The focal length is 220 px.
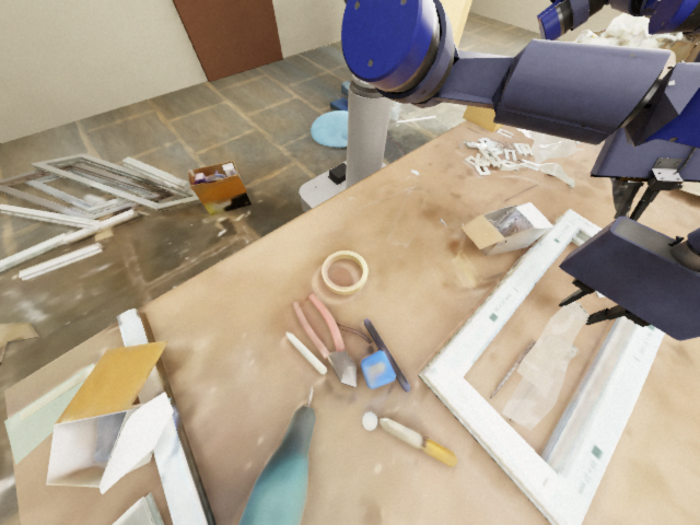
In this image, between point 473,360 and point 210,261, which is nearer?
point 473,360

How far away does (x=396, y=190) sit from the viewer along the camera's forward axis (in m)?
0.622

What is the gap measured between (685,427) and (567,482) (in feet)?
0.885

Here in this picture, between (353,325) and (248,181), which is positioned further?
(248,181)

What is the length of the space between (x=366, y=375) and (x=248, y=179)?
5.799ft

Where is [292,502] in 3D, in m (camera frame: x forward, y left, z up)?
(0.273, 0.070, -0.293)

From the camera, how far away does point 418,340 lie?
427mm

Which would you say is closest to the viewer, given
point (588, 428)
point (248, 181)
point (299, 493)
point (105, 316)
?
point (299, 493)

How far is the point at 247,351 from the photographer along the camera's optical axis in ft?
1.348

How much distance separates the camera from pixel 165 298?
457 mm

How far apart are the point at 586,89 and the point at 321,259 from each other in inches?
17.23

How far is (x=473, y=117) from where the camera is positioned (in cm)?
78.3

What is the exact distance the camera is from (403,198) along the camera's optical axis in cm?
60.8

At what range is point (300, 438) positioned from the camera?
313mm

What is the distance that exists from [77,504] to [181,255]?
4.311 feet

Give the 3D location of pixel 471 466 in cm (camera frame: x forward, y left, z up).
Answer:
(33.9, -18.5, -30.9)

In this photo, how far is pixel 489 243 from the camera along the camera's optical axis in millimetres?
449

